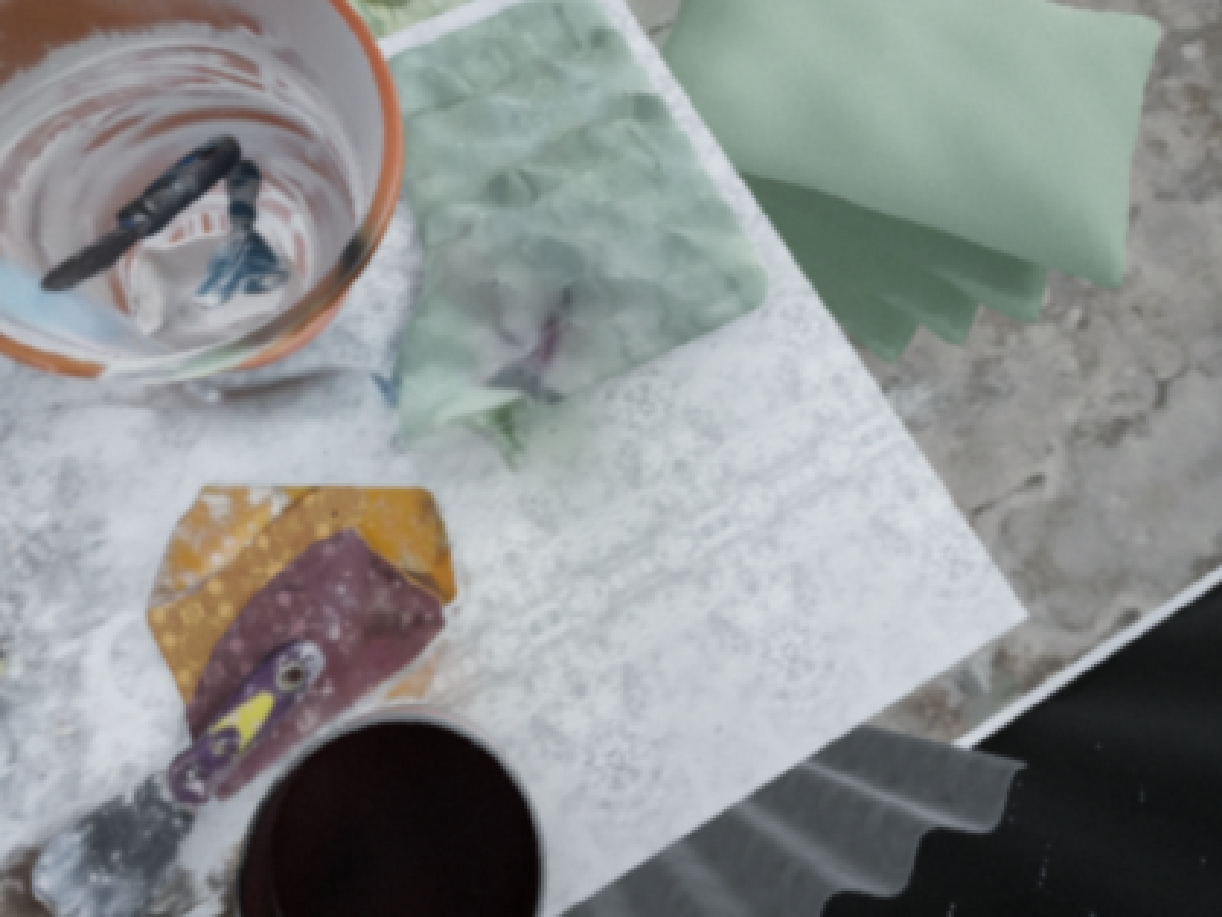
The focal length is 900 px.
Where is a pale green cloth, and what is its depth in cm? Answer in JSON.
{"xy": [548, 231], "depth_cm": 67.7}
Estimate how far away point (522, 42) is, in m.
0.74
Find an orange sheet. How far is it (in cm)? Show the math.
Pixel: (181, 612)
Edges: (145, 614), (439, 501)
Size in pixels = sqrt((439 - 145)^2 + (614 - 501)^2) = 315 px
Physical size: about 20.9 cm
Depth = focal length * physical size / size in pixels = 900 * 20.9 / 315 = 59.7 cm
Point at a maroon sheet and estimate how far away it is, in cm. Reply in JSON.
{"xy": [368, 615], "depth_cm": 61.2}
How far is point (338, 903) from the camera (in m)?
0.56
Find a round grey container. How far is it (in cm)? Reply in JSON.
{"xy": [432, 804], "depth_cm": 58.1}
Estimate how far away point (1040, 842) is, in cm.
108.1
